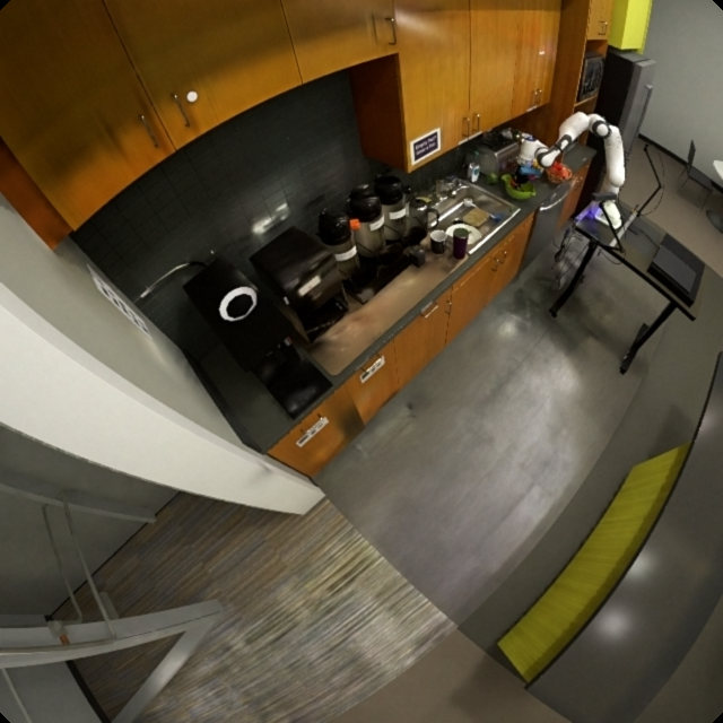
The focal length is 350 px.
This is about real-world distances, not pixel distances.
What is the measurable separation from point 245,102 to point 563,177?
2.15 metres

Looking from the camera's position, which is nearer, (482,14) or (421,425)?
(482,14)

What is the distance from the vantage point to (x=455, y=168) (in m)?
2.05

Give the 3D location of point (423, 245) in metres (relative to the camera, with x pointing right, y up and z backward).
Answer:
(0.326, 0.614, -1.754)

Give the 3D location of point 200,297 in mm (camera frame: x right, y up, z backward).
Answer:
(-580, 230, -1146)

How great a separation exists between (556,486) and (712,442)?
1.03 m

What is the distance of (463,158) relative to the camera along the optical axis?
2032 mm

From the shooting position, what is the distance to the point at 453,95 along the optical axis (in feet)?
3.84

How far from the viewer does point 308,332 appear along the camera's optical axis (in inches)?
61.54

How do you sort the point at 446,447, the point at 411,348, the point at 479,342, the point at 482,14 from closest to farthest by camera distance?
1. the point at 482,14
2. the point at 411,348
3. the point at 446,447
4. the point at 479,342

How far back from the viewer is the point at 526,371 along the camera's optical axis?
2248 millimetres

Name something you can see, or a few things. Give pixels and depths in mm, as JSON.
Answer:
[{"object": "light brown mat", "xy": [353, 338], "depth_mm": 1547}, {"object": "cabinet door", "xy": [525, 63], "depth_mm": 1271}]

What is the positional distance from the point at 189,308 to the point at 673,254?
105.77 inches

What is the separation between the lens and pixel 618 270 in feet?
8.29

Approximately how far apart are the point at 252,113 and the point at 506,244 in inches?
62.97

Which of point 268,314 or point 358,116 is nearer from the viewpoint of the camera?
point 268,314

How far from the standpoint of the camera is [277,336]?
3.345ft

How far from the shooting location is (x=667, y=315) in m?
1.70
